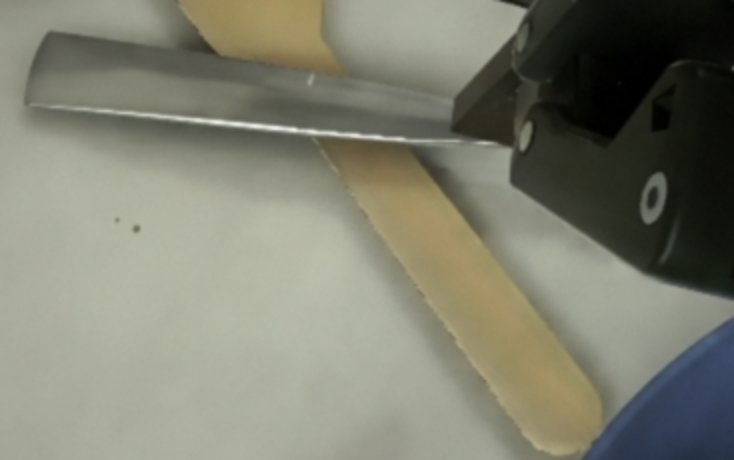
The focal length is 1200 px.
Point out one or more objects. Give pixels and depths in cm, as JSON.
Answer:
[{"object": "wooden utensil", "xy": [527, 395], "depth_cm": 24.5}, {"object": "steel fork", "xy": [293, 103], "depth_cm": 26.6}]

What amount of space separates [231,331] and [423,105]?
0.210ft

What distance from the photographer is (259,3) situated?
281 millimetres

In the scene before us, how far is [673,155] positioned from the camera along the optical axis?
0.12 metres

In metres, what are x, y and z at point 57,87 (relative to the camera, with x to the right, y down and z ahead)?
(-0.069, -0.032, 0.278)

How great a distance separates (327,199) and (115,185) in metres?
0.05

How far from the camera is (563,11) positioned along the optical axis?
6.44 inches

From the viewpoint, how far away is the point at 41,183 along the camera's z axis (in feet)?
0.90

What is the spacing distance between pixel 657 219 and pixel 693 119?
0.01 m

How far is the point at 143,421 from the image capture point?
25.5 centimetres

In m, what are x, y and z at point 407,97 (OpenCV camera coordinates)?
(0.009, -0.029, 0.264)

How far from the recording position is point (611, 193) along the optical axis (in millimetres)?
133

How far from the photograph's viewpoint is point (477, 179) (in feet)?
0.87

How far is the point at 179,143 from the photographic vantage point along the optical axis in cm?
27.5

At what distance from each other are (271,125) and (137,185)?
0.110 feet
